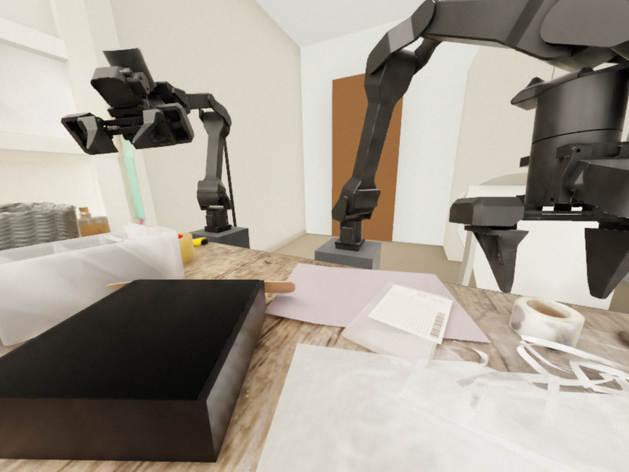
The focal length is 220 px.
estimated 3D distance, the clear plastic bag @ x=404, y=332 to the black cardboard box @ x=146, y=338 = 24.2 cm.
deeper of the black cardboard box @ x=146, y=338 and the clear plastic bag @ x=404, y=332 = The clear plastic bag.
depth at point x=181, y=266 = 38.2 cm.
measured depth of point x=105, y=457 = 13.7 cm.
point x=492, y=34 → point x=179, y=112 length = 44.5 cm.
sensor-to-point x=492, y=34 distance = 25.4 cm.
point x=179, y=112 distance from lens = 37.5 cm.
